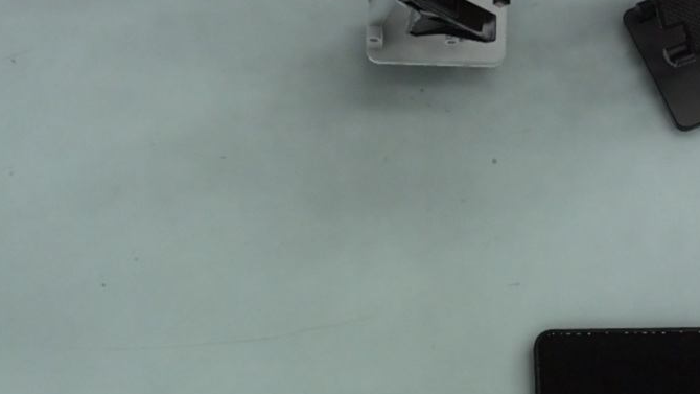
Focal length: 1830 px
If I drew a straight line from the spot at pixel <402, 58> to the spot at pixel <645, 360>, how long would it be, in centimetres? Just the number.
30
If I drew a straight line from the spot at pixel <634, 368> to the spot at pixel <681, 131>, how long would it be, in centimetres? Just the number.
21
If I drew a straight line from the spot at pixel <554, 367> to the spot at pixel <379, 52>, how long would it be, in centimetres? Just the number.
29
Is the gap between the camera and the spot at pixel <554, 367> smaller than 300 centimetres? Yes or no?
Yes.
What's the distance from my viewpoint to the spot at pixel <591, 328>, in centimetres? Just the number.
141
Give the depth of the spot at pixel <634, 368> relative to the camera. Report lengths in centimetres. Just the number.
139
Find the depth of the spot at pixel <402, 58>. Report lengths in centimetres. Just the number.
146
